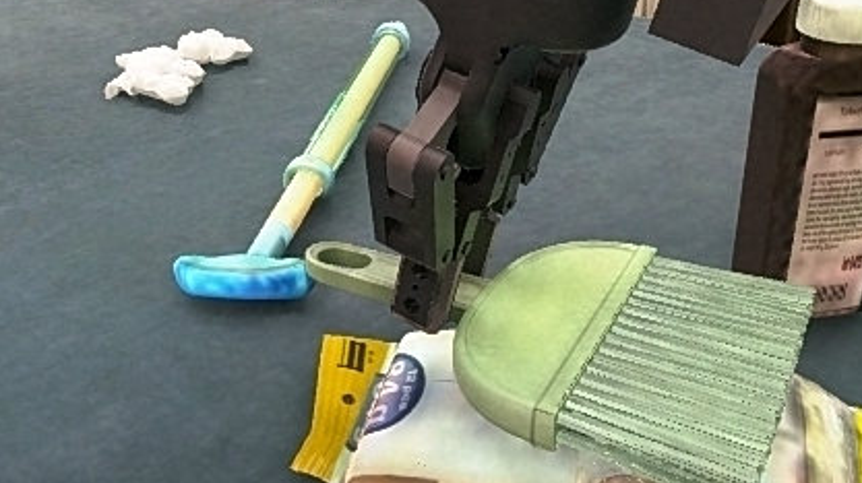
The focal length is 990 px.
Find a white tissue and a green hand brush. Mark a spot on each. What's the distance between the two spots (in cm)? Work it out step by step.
White tissue: pixel (137, 67), depth ≈ 77.7 cm
Green hand brush: pixel (676, 378), depth ≈ 32.6 cm
Gap in the image plane ≈ 34.2 cm
Depth gap = 77.7 - 32.6 = 45.1 cm
Total distance = √(gap in the image plane² + depth gap²) = √(34.2² + 45.1²) = 56.6 cm
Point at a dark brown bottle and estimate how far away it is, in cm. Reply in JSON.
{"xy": [813, 147], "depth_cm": 43.7}
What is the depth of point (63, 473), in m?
0.409
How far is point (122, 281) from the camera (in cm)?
54.1
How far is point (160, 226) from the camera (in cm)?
59.6
